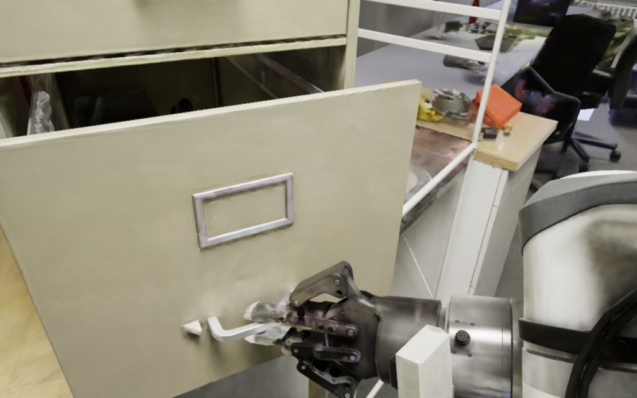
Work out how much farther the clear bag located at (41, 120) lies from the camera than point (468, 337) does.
123 mm
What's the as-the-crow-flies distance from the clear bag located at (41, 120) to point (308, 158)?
284 mm
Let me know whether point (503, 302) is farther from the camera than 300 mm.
yep
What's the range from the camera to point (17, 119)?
557 mm
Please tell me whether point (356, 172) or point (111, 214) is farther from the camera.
point (356, 172)
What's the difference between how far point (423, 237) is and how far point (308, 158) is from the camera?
1155 mm
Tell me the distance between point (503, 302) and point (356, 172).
171 mm
